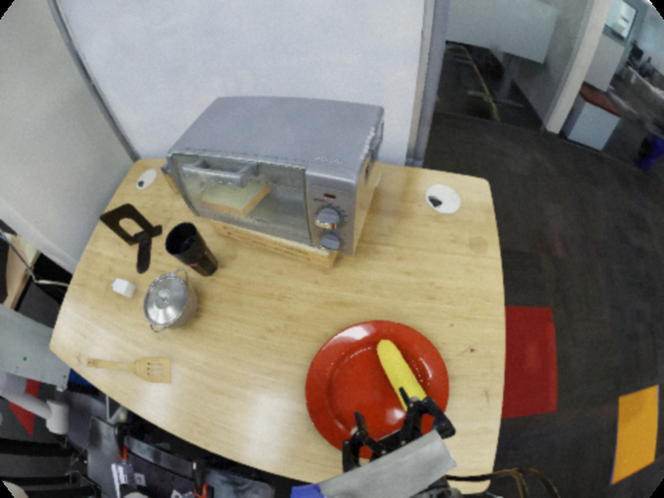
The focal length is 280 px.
Input: Compute the depth of the white grommet cover at (x=444, y=197) in camera coordinates. (in centimetres) Round it. Say it as you would aloud.
Output: Sixty-five centimetres.
Input: Which of the black bookend at (x=144, y=237) and the wooden slotted spatula at (x=136, y=368) is at the greater distance from the camera?
Output: The black bookend.
Input: How far away from the viewer does the black cup at (x=196, y=257) sit? (in centimetres) Round it. Say it as you would aloud.
Output: Fifty-one centimetres.
Input: How far into the scene is the grey toaster oven at (x=249, y=174), counting from the camera? (in centimetres) Round it. Say it as you would aloud.
Output: Forty-one centimetres.
Input: Taking pixel (x=230, y=142) as the closer one, how much farther is the pot lid at (x=167, y=289)? (in centimetres) Round it. Say it as you would aloud.
Output: Seven centimetres.
Input: What's the z-distance of the wooden slotted stand at (x=267, y=243) from the camera? (in centimetres) Round it. Say it as you would aloud.
Output: Fifty-eight centimetres.
Input: Find which of pixel (x=538, y=407) and pixel (x=117, y=298) lies farther from the camera.
Output: Pixel (x=538, y=407).
